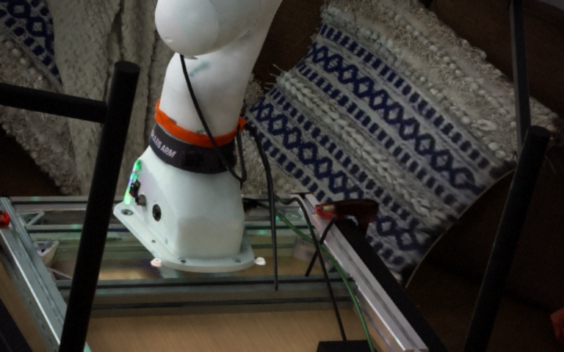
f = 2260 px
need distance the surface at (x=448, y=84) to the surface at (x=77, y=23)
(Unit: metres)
Roughly 0.62m
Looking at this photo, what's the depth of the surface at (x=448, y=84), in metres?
Roughly 3.70m
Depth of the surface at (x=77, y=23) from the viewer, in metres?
Roughly 3.74m
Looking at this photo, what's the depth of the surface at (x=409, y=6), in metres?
Roughly 3.82m
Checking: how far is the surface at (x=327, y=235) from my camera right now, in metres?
Roughly 3.24m
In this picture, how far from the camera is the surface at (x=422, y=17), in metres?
Roughly 3.79m
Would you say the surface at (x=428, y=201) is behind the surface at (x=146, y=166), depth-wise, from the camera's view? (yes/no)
Yes
